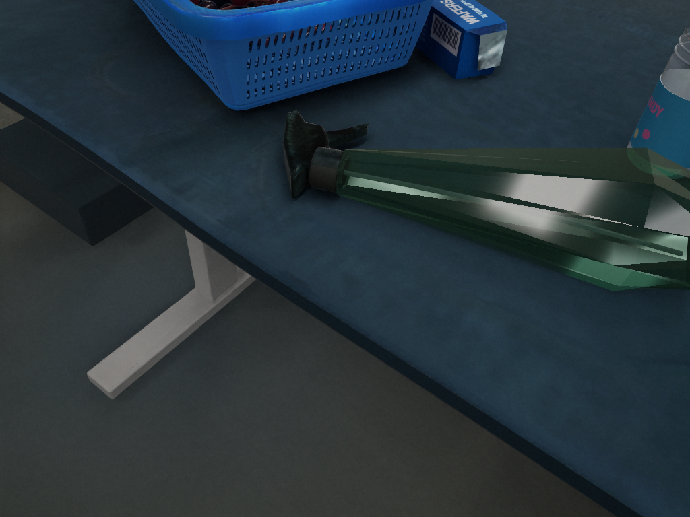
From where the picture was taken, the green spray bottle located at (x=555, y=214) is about 36.1 cm away.
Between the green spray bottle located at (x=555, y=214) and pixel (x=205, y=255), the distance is 89.0 cm.
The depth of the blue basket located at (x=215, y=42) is 44.2 cm.
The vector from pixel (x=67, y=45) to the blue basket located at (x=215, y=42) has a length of 22.8 cm.
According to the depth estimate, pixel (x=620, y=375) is 34.2 cm from the camera.
